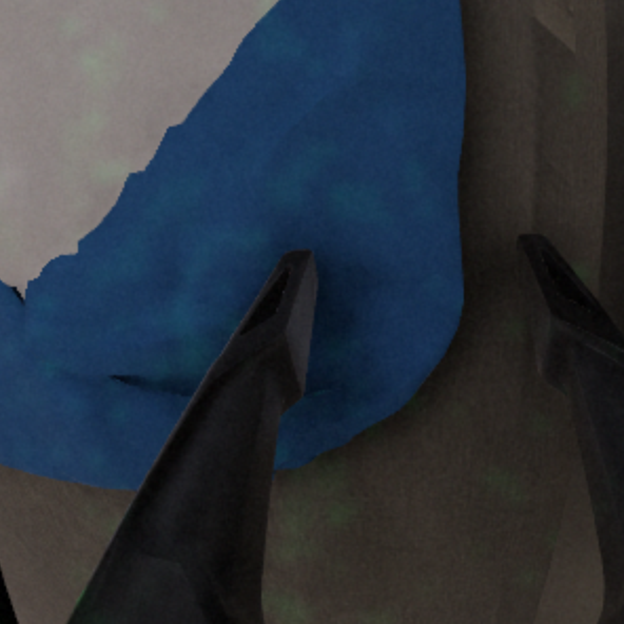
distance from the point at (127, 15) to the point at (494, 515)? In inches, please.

approx. 6.0 in

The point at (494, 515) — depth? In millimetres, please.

approx. 129 mm

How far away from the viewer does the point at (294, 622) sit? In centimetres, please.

approx. 15.8 cm

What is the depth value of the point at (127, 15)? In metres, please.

approx. 0.096 m

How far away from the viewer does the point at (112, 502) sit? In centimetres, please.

approx. 16.0 cm

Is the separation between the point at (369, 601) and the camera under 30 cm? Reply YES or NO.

YES

